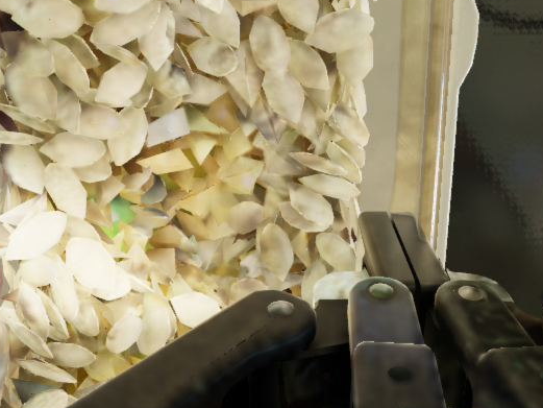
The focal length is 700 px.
Input: depth from camera for the seeds at (238,123)
[centimetres] Leave out the unit.
Output: 19.9
Input: Find the depth of the spot at (294,166). [centimetres] Leave out the unit.
Output: 20.0
Input: The spot at (449,351) or the spot at (15,292): which one is nearer the camera?
Output: spot at (449,351)
Input: Camera distance of the spot at (148,169) in centimetres? Leave out the unit.
Output: 20.7
Input: Who is nearer to the camera, the spot at (119,343) or the spot at (388,326)?
Output: spot at (388,326)
Input: Estimate depth: the spot at (240,239). [centimetres] Leave out the unit.
Output: 22.3
